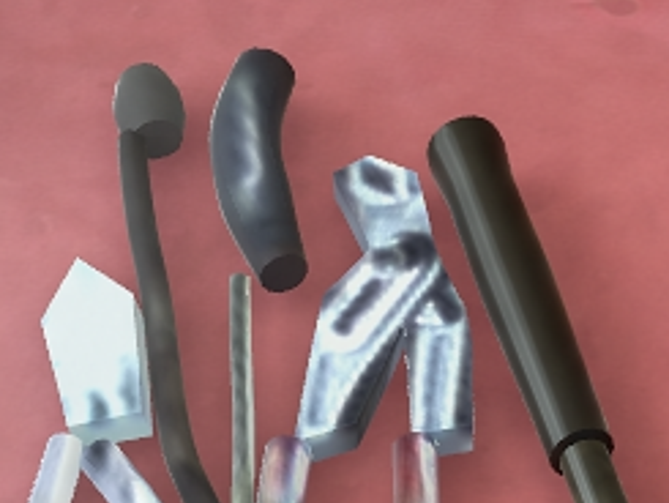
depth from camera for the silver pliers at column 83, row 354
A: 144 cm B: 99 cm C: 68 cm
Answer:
C
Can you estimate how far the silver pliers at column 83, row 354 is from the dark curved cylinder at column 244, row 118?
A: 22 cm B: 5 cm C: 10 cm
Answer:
C
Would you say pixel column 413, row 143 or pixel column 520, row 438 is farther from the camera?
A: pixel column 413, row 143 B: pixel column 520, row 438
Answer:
A
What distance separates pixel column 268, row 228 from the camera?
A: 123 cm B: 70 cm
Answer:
B
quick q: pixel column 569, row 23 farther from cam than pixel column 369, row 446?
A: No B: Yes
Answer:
B
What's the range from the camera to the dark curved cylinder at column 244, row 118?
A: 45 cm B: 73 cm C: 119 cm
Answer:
B
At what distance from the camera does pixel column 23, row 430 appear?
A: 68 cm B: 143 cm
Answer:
A
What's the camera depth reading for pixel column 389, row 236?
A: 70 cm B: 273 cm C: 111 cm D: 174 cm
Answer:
A
